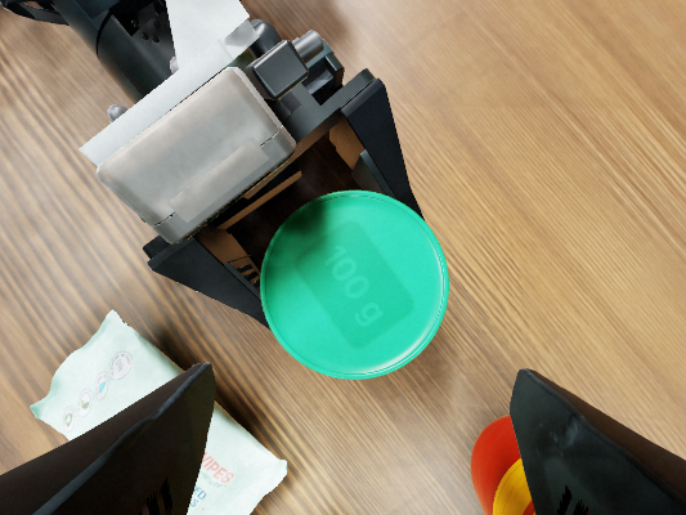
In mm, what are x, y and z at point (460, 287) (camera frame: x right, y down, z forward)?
(68, 17, 218)

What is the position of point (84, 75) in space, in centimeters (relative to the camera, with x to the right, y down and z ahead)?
(-15.1, -10.7, 23.1)

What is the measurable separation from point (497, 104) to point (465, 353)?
14.5cm

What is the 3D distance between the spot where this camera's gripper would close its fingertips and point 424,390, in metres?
0.128

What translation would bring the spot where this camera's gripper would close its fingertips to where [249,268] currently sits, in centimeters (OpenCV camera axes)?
(-5.5, -3.0, 9.9)

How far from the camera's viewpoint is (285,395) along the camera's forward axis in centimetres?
22.1

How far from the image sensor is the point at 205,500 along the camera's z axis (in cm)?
19.5

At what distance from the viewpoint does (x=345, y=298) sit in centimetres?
13.4

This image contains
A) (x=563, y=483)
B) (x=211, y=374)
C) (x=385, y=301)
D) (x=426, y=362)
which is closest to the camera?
(x=563, y=483)

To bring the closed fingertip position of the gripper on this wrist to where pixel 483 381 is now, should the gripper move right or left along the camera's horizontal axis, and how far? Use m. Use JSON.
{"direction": "right", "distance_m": 0.074}

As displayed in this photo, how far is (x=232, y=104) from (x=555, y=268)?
0.199 m

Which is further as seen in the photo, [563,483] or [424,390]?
[424,390]

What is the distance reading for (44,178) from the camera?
23.1cm

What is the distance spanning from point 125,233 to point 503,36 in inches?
9.76

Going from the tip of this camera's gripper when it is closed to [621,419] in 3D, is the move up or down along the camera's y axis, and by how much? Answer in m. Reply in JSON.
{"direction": "down", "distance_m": 0.056}

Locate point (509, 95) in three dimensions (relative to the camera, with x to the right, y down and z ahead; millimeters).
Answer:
(97, -94, 220)

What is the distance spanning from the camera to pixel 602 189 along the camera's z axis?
216 mm

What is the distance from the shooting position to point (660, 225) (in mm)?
214

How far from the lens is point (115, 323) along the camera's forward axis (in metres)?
0.196

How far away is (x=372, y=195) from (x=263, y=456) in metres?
0.149

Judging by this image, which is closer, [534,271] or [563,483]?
[563,483]

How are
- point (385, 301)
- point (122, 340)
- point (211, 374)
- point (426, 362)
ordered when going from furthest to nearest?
point (426, 362), point (122, 340), point (385, 301), point (211, 374)

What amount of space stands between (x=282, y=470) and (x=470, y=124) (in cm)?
21.8

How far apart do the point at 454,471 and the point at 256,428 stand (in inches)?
4.54

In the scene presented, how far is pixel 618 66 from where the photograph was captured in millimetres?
217

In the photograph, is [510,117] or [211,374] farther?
[510,117]

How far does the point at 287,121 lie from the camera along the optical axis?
15.0 cm
